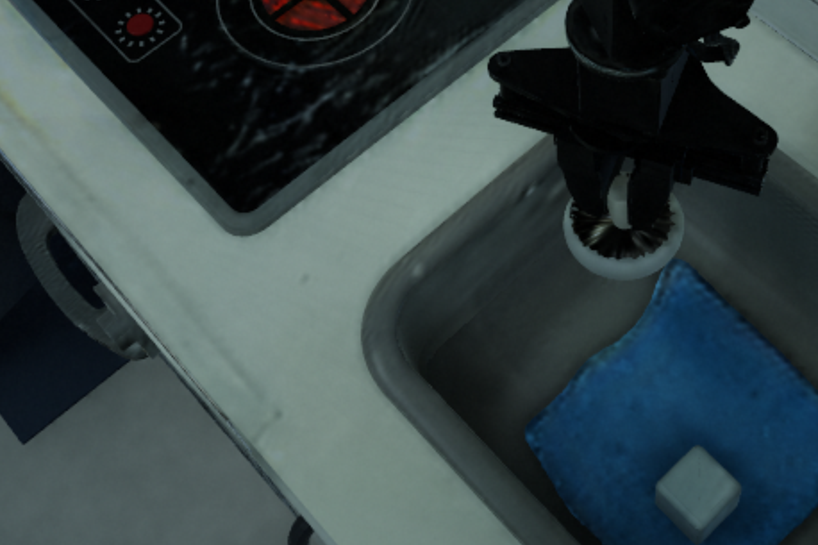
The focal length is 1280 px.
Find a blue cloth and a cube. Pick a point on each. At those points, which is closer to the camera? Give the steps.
Blue cloth: at (679, 352), depth ≈ 54.7 cm
Cube: at (695, 511), depth ≈ 48.5 cm
Compare the depths: 48.5 < 54.7
Closer: cube
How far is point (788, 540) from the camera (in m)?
0.51
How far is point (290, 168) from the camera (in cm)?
53.1
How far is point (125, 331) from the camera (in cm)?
54.7
